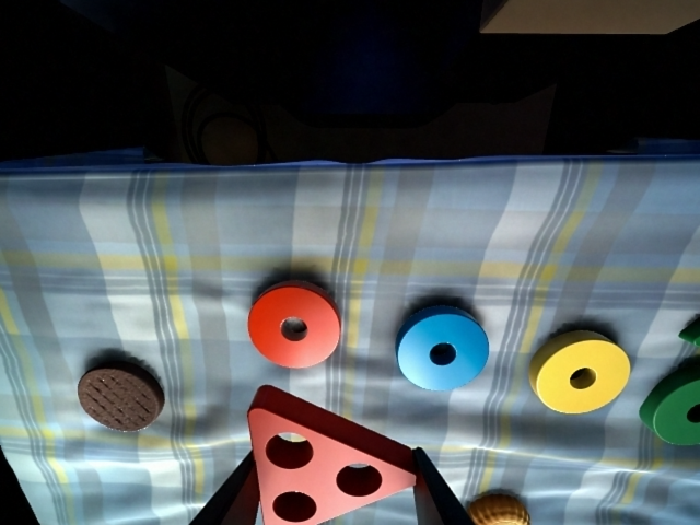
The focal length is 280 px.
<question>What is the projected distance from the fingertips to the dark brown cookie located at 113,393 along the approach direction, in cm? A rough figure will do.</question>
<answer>About 7cm</answer>
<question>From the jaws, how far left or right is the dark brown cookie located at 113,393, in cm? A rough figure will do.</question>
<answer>Left: 12cm</answer>
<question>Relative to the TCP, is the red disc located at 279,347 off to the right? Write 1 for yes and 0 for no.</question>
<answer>0</answer>
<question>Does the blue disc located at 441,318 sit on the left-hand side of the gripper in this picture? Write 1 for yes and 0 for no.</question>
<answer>0</answer>
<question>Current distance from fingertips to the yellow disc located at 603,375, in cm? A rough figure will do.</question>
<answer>About 14cm</answer>
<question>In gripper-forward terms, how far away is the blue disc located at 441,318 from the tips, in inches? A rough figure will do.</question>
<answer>About 2in</answer>
